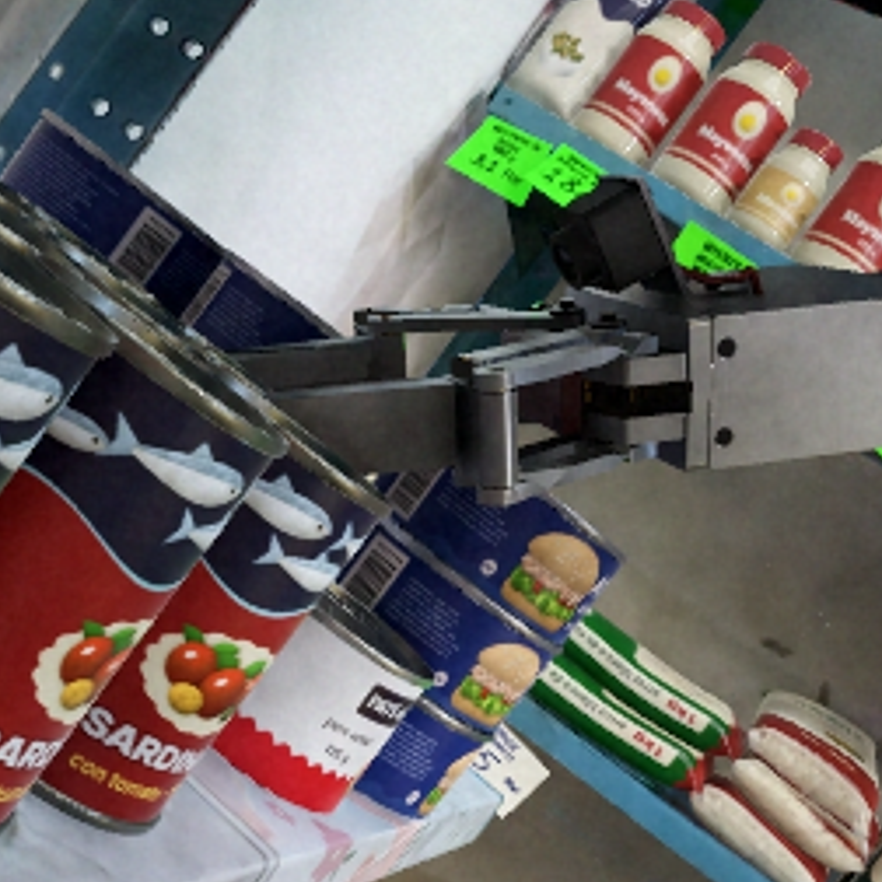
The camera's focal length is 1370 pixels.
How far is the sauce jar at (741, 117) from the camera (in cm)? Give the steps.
True size ≈ 14.4 cm
Endpoints: (686, 194), (789, 52)
Size in the image = √((789 − 686)² + (194 − 52)²) = 175 px
Depth = focal length × true size / size in the image = 1370 × 14.4 / 175 = 112.7 cm
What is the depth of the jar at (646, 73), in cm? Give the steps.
True size ≈ 7.4 cm
Endpoints: (619, 54), (688, 104)
Size in the image = √((688 − 619)² + (104 − 54)²) = 85 px
Depth = focal length × true size / size in the image = 1370 × 7.4 / 85 = 119.3 cm
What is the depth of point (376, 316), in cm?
40.8
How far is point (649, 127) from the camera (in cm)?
118.6
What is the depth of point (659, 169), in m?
1.17
